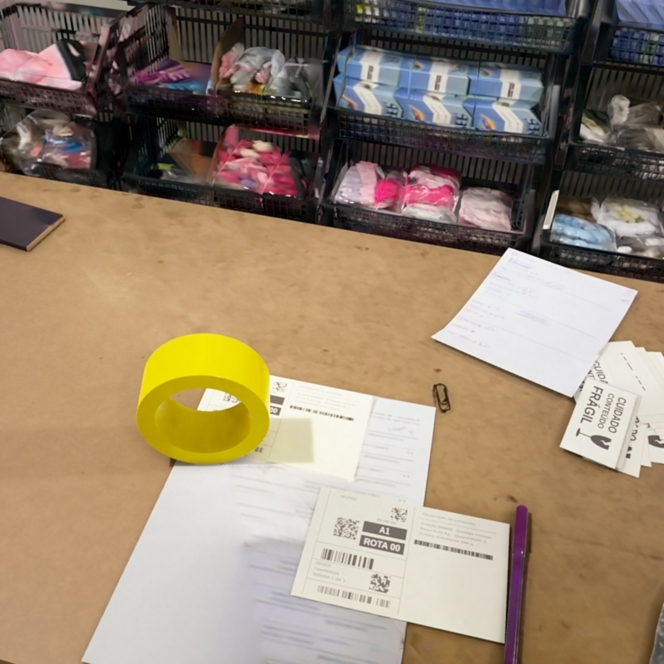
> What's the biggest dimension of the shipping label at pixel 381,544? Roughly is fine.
15 cm
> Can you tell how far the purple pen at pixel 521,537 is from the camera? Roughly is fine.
58 cm
